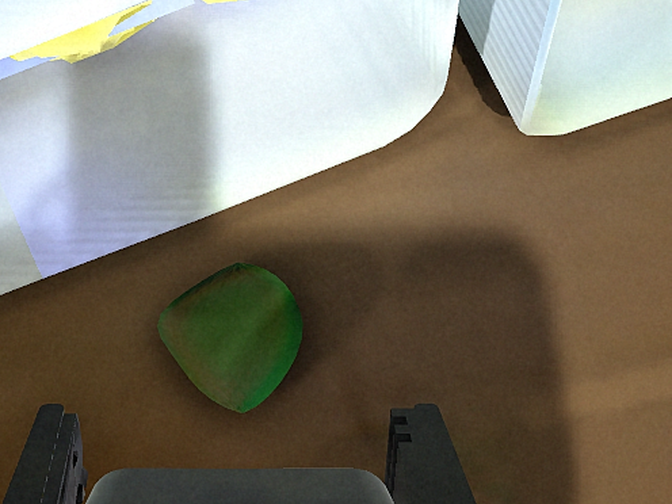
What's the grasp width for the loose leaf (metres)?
0.026

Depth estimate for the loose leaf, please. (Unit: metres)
0.200

